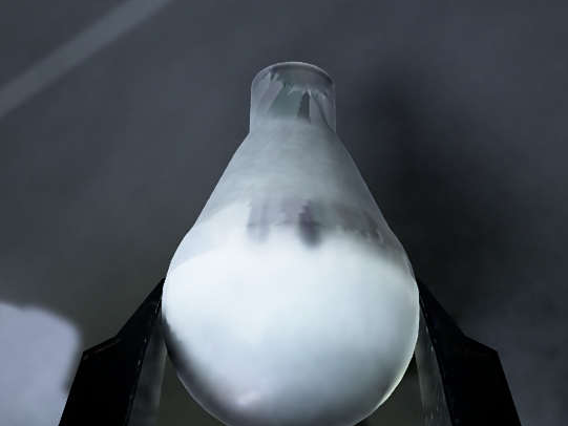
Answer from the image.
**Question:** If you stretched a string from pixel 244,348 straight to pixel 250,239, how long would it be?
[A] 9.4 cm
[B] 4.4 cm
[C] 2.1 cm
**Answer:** [C]

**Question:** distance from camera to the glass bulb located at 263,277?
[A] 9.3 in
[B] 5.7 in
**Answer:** [B]

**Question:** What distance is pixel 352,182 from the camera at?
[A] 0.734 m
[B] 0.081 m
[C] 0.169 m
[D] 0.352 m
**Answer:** [C]

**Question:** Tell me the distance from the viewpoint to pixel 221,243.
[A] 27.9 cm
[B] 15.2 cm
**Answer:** [B]

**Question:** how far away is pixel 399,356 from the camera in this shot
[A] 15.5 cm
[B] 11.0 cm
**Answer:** [A]

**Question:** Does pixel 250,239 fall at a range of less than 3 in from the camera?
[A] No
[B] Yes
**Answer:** [A]

